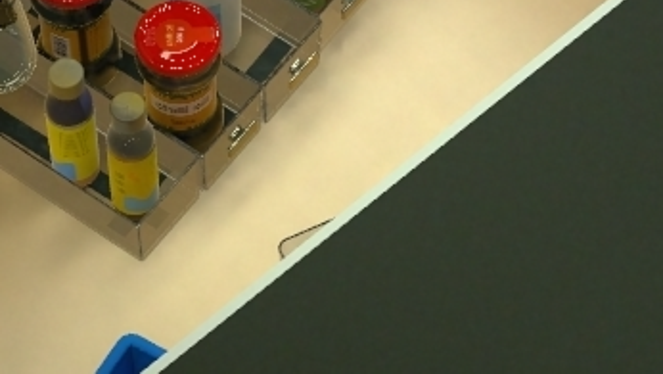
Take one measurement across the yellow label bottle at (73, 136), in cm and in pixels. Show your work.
Real span ≈ 3.9 cm
Opposite edges: (48, 140), (97, 134)
Span in the image = sqrt((97 - 48)^2 + (140 - 134)^2) = 49 px
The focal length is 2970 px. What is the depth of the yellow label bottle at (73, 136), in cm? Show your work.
Depth = focal length * real span / span in the image = 2970 * 3.9 / 49 = 236.4 cm
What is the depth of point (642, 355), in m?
1.820
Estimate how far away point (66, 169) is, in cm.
232.9
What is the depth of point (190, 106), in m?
2.315
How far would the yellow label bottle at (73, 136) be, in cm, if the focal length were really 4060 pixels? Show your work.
Depth = focal length * real span / span in the image = 4060 * 3.9 / 49 = 323.1 cm
